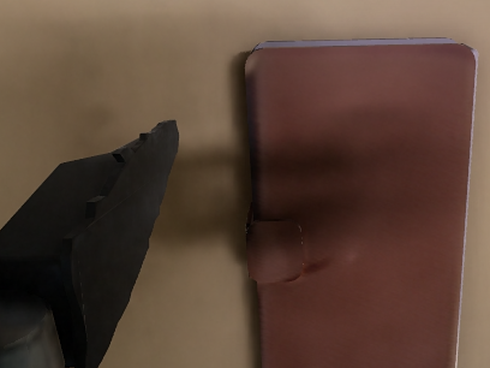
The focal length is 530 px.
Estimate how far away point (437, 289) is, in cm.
21.5
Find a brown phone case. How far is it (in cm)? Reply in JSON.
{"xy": [332, 342], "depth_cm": 22.1}
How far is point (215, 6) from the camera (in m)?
0.200
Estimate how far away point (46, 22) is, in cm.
19.9
